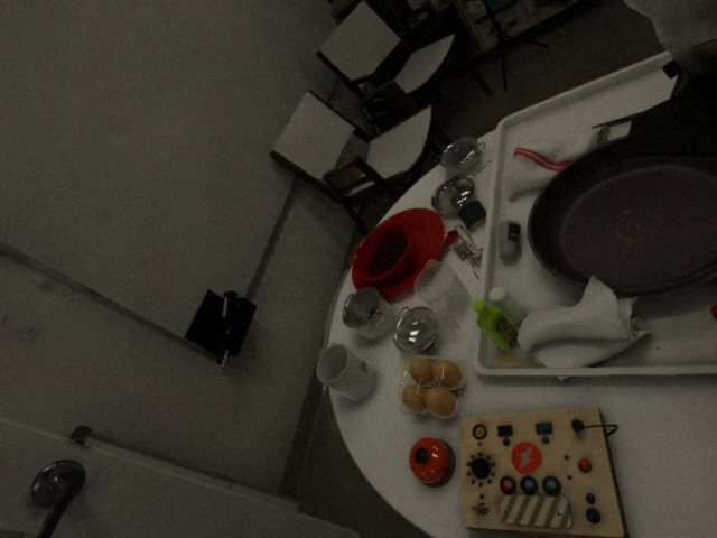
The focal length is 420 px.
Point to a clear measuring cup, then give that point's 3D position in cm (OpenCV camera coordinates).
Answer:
[437, 280], at (15.5, 2.3, 82.2)

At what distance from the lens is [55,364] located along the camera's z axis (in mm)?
1176

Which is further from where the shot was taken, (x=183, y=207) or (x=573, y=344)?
(x=183, y=207)

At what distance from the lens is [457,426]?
67.7 cm

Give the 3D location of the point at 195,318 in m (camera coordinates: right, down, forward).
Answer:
(-0.587, 0.179, 1.507)

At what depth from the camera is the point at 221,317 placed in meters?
1.553

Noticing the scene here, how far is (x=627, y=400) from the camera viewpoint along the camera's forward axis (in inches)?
21.72

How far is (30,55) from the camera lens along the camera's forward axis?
1.273 m

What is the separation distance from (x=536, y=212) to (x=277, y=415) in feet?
4.497

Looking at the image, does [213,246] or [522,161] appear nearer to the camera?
[522,161]

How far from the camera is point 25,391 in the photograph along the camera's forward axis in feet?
3.652

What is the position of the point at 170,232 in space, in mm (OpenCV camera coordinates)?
(-676, -131, 1509)

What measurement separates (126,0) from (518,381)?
185.5 centimetres

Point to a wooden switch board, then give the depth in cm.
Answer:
(513, 478), 55.8 cm

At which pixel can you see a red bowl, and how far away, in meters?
(362, 270), 0.996 meters

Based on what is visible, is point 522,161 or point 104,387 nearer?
point 522,161

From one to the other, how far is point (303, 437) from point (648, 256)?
1.537 metres

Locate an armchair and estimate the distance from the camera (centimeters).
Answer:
[413, 90], 214.9 centimeters

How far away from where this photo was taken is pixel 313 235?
2.121 metres

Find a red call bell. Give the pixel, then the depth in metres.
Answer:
[428,465], 0.629 metres

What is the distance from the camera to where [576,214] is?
751mm

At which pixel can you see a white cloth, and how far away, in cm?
(548,331), 61.1 cm

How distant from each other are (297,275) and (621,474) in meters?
1.603
